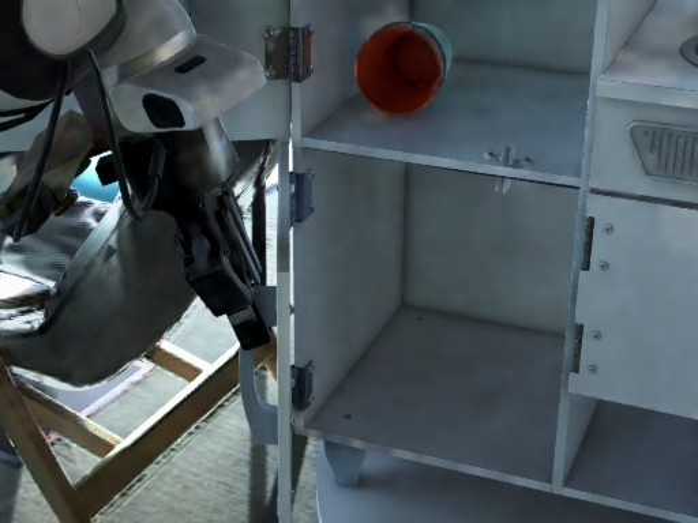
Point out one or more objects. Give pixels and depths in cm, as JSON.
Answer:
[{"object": "orange cup", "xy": [406, 64], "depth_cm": 118.8}]

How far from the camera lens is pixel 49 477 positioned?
2.10 metres

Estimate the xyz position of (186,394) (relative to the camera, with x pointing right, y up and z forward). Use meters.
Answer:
(-0.309, -0.252, 2.416)

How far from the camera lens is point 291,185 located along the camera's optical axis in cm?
107.3

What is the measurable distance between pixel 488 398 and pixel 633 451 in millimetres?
153

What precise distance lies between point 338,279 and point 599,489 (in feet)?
1.02

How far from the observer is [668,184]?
37.82 inches

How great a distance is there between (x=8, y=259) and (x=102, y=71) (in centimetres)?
170.3

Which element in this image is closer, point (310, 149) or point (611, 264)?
point (611, 264)

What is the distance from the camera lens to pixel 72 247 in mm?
2465

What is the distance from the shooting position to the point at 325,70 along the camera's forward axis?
109.7cm

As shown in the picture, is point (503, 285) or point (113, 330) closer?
point (503, 285)

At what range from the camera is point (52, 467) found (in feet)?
6.89

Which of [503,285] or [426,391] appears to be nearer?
[426,391]

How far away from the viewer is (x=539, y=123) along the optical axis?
1111 millimetres

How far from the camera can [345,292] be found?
4.082ft

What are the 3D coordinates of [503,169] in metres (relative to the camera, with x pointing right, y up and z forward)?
(0.123, 0.073, 1.017)

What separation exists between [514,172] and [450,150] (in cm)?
6.2
